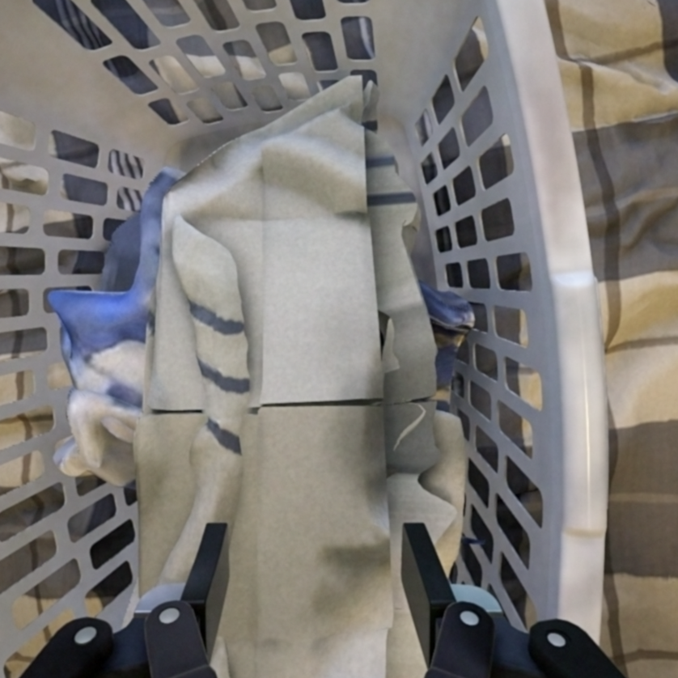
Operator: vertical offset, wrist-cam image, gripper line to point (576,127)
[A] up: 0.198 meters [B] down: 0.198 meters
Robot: A
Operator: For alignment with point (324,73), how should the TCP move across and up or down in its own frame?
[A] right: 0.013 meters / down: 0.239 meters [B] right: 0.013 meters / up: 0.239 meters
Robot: B
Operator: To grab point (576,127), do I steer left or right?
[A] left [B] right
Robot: B
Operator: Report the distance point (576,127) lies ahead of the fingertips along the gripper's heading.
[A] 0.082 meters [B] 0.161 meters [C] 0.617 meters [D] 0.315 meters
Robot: D
